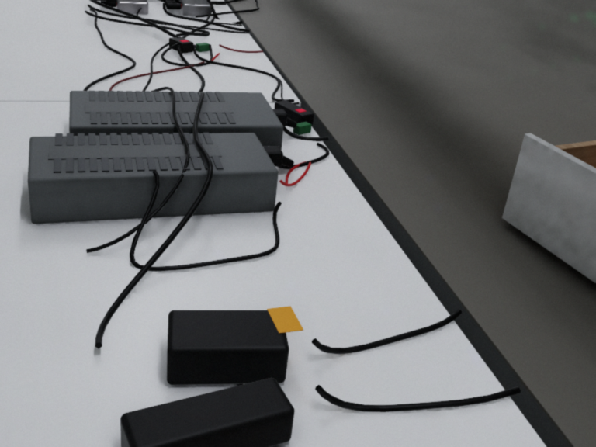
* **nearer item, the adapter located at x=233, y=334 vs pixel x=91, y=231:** adapter located at x=233, y=334
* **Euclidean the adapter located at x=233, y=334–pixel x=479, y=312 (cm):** 22.9
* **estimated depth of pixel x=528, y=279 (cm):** 66.9
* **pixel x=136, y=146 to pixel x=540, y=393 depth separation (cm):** 20.8
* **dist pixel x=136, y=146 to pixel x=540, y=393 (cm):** 45.4
